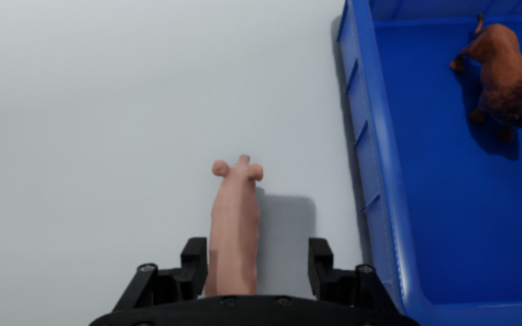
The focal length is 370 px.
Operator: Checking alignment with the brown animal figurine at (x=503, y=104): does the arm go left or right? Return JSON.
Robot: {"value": "right"}
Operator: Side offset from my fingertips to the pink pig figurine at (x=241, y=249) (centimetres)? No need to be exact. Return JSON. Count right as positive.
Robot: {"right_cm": -1}
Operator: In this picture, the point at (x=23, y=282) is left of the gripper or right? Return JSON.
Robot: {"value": "left"}
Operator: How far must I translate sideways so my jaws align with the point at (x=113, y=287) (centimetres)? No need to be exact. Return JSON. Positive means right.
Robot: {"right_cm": -9}
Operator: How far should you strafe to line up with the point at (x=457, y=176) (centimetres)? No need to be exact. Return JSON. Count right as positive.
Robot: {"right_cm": 14}
